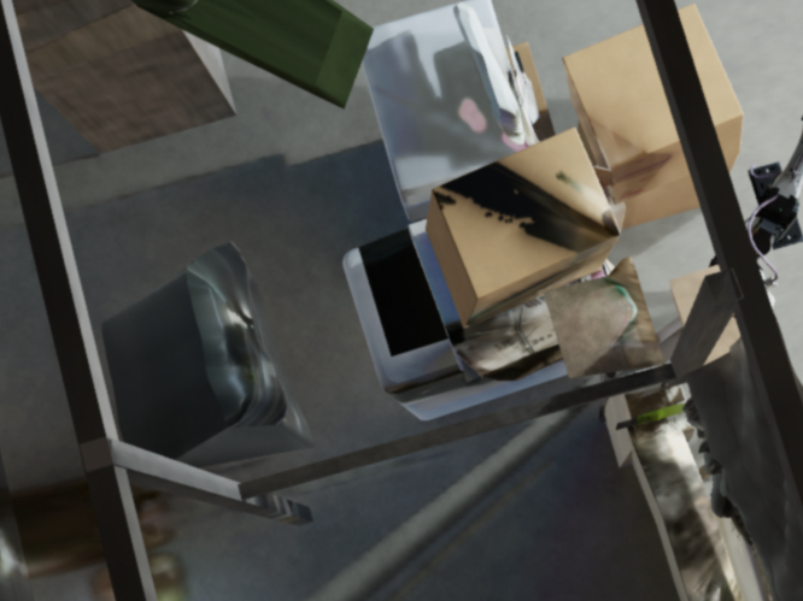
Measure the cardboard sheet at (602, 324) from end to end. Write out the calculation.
Physical size: about 23.1 cm
Opposite edges: (589, 280), (617, 371)
Apparent size = sqrt((617 - 589)^2 + (371 - 280)^2) = 95 px
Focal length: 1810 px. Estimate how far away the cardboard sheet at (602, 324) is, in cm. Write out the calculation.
Depth = focal length * physical size / apparent size = 1810 * 23.1 / 95 = 440.1 cm
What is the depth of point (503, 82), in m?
4.58
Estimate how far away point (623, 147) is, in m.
4.78
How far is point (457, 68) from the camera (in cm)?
490.6
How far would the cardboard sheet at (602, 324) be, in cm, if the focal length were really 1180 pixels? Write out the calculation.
Depth = focal length * physical size / apparent size = 1180 * 23.1 / 95 = 286.9 cm
